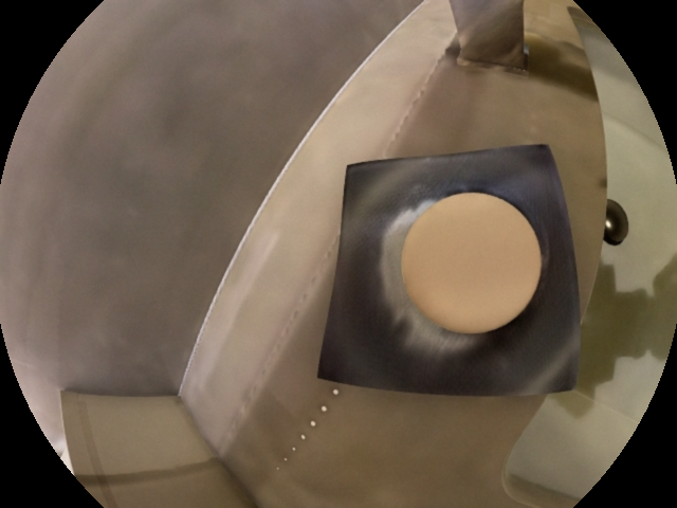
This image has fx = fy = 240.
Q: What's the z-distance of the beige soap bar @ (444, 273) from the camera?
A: approx. 7.0 centimeters
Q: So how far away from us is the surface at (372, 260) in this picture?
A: approx. 9.0 centimeters
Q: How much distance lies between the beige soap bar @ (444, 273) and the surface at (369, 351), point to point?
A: approx. 3.6 centimeters
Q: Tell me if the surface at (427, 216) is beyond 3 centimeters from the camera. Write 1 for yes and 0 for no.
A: 1
